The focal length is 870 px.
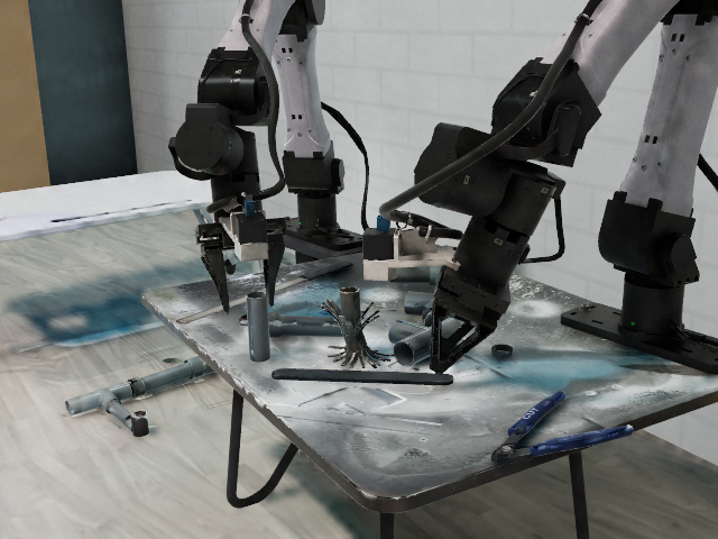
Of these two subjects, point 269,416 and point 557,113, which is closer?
point 557,113

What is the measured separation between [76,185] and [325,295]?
1082 mm

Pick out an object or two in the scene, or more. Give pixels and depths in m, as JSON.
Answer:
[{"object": "fringed grey pipe", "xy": [348, 298], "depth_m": 0.882}, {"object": "long flat black bar", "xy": [358, 378], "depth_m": 0.851}, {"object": "blue handled cutting pliers", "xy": [603, 435], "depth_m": 0.716}, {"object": "white lap table", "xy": [52, 208], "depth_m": 1.758}]

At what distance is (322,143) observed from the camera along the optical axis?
51.47 inches

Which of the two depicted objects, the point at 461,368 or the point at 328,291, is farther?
the point at 328,291

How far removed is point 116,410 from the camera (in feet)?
4.69

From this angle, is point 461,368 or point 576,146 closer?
point 576,146

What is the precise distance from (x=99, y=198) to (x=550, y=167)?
0.96 metres

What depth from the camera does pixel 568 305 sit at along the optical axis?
3.472 ft

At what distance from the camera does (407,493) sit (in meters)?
0.65

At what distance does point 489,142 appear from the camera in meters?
0.67

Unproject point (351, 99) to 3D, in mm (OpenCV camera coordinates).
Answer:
(-16, -384, 1962)

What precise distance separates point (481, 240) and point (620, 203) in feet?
0.65

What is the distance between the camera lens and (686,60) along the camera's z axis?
851 millimetres

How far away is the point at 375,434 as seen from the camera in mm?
748

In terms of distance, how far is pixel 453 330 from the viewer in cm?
92.5

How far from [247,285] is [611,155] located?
0.60 meters

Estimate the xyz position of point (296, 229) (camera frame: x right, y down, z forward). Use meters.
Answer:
(-0.100, -0.064, 1.397)
